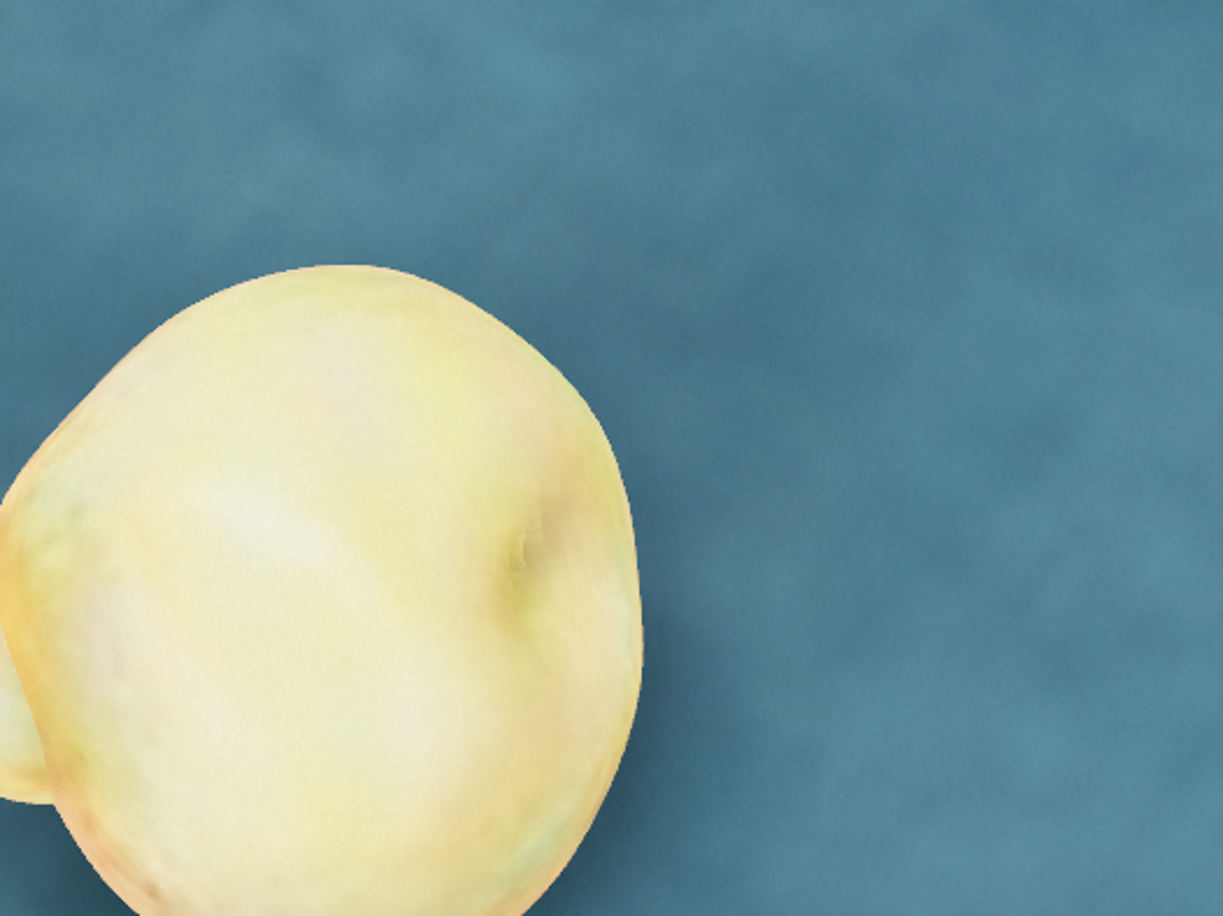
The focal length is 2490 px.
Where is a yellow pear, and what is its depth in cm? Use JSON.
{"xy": [296, 752], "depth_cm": 23.9}
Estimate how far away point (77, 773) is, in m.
0.25
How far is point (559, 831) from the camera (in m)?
0.25
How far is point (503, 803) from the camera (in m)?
0.25
